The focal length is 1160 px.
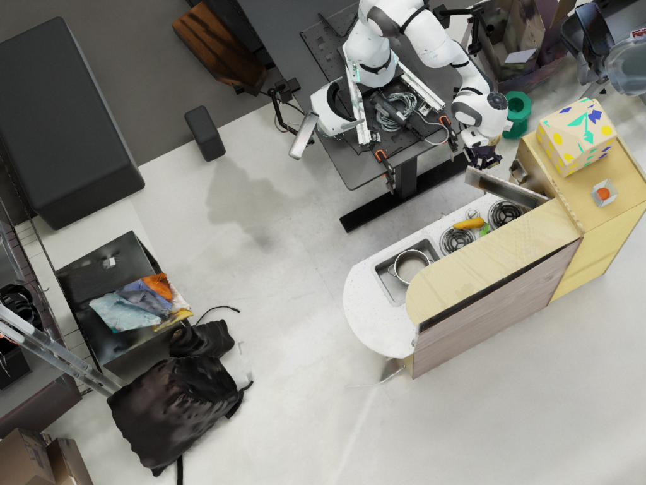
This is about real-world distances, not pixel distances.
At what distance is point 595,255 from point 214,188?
64.79 inches

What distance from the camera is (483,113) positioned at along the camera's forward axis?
3657 mm

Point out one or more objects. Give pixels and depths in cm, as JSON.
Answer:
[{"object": "beige patterned cube", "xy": [575, 141], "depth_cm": 367.0}, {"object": "microwave door", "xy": [478, 177], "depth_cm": 391.8}, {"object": "carrot toy", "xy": [472, 223], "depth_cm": 420.5}, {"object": "backpack", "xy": [174, 412], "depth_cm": 434.2}, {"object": "grey cable", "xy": [391, 96], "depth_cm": 421.8}, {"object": "crumpled cloths", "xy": [137, 305], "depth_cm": 427.5}]

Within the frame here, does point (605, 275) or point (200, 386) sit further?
point (605, 275)

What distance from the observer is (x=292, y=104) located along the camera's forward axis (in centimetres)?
504.4

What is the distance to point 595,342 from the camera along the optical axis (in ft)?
15.308

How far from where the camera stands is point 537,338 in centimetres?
468.6

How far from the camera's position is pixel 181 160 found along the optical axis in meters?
5.004

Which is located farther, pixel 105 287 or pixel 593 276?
pixel 593 276

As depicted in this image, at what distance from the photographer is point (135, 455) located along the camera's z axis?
4.661 m

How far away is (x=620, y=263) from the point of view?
4.750 meters

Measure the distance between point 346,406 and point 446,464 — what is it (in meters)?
0.454

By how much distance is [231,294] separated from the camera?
4.822 m

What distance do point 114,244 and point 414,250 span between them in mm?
1143

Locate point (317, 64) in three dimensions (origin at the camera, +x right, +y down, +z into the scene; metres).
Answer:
(-0.020, -0.661, 4.316)

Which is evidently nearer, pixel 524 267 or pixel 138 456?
pixel 524 267

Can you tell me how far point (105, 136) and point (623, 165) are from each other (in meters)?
2.080

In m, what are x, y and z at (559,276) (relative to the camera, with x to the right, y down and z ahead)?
(0.858, 0.122, 4.211)
